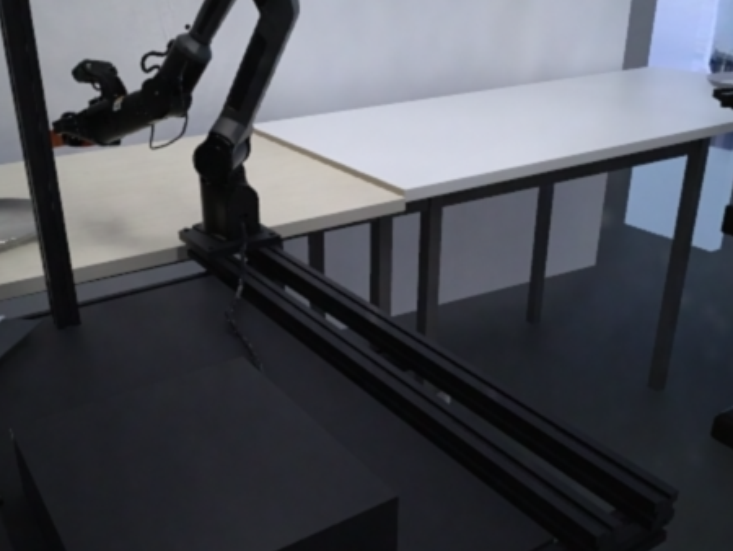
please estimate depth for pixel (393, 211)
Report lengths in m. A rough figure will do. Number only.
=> 1.5
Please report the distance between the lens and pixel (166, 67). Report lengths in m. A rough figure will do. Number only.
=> 1.1
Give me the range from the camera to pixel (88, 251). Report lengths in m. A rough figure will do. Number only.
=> 1.2
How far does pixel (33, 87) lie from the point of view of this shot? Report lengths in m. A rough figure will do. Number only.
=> 0.9
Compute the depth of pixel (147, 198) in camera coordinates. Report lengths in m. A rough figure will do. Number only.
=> 1.5
